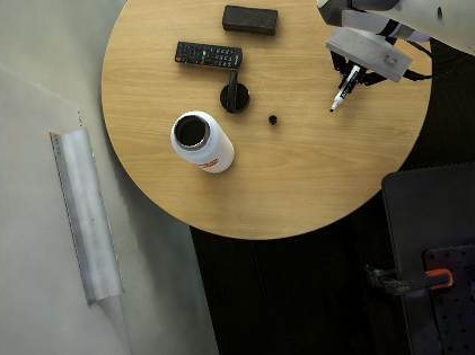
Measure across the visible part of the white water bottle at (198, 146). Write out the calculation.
Physical size: about 8.5 cm
Edge pixels: (186, 159), (219, 126)
Apparent size = sqrt((219 - 186)^2 + (159 - 126)^2) = 47 px
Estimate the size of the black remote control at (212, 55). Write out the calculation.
Physical size: about 15.9 cm
Edge pixels: (176, 52), (242, 59)
Apparent size = sqrt((242 - 176)^2 + (59 - 52)^2) = 66 px
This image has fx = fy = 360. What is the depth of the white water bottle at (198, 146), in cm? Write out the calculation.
Depth = focal length * physical size / apparent size = 360 * 8.5 / 47 = 65.1 cm
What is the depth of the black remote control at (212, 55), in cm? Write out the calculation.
Depth = focal length * physical size / apparent size = 360 * 15.9 / 66 = 86.7 cm
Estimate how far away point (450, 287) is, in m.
0.621
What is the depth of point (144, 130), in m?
0.879
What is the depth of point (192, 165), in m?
0.851
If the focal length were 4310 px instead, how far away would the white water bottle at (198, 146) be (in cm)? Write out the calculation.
Depth = focal length * physical size / apparent size = 4310 * 8.5 / 47 = 779.5 cm
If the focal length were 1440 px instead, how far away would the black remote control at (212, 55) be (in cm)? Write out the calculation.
Depth = focal length * physical size / apparent size = 1440 * 15.9 / 66 = 346.9 cm
